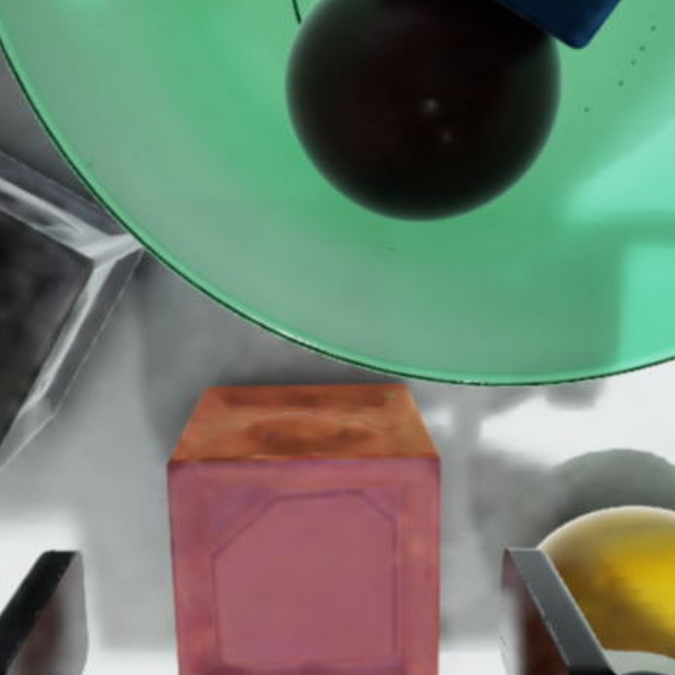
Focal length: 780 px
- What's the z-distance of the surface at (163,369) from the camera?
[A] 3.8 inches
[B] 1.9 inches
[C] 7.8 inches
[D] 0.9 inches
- [C]
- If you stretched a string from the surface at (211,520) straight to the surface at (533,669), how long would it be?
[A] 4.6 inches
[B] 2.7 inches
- [B]
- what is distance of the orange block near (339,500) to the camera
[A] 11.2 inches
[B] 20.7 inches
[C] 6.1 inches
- [C]
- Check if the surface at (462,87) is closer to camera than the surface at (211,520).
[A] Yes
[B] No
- [A]
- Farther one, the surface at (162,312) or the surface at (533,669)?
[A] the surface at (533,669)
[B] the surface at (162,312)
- [B]
